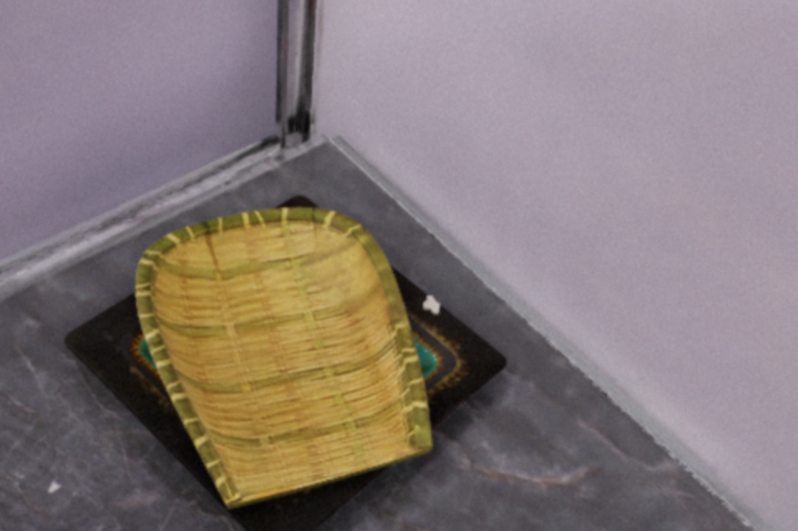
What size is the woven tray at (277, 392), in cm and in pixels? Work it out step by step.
Physical size ≈ 16.2 cm
Opposite edges: (162, 381), (406, 312)
Size in the image = √((406 − 162)² + (381 − 312)²) = 254 px
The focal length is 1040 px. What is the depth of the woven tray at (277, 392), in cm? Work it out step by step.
Depth = focal length × physical size / size in the image = 1040 × 16.2 / 254 = 66.3 cm
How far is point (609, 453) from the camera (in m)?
0.693
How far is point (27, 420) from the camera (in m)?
0.650
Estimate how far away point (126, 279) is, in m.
0.732
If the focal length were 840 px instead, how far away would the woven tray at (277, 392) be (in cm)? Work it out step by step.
Depth = focal length × physical size / size in the image = 840 × 16.2 / 254 = 53.6 cm
